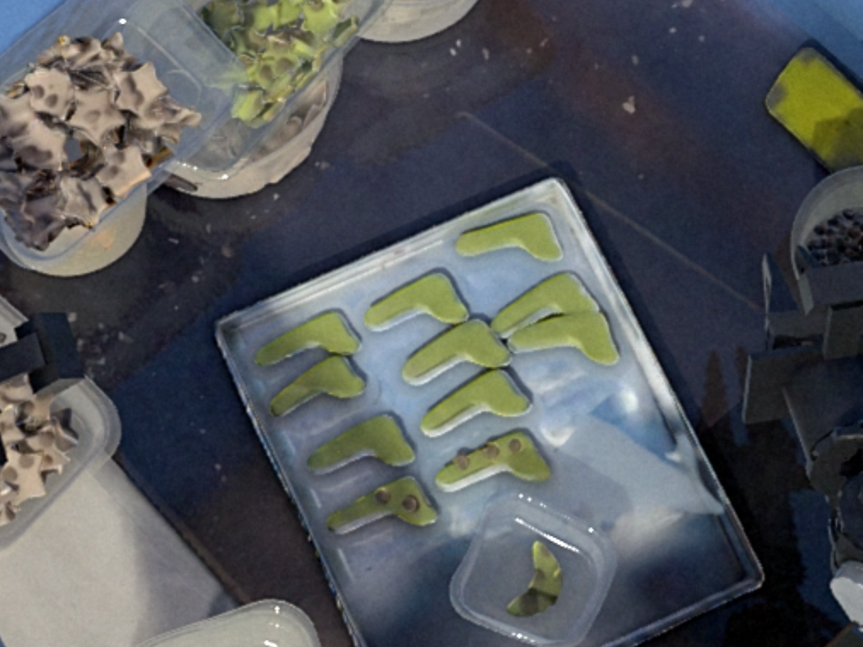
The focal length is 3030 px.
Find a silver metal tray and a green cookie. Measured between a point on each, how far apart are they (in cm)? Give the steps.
Silver metal tray: at (686, 524), depth ≈ 198.4 cm
Green cookie: at (474, 332), depth ≈ 202.3 cm
Difference in the image plane ≈ 18.2 cm
Depth difference = 202.3 − 198.4 = 3.9 cm
Distance = √(difference in the image plane² + depth difference²) = √(18.2² + 3.9²) = 18.6 cm
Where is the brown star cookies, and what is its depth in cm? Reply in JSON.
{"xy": [31, 159], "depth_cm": 189.5}
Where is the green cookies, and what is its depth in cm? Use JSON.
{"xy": [287, 53], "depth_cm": 202.0}
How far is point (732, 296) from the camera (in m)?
2.043
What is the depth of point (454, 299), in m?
2.033
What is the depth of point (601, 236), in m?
2.059
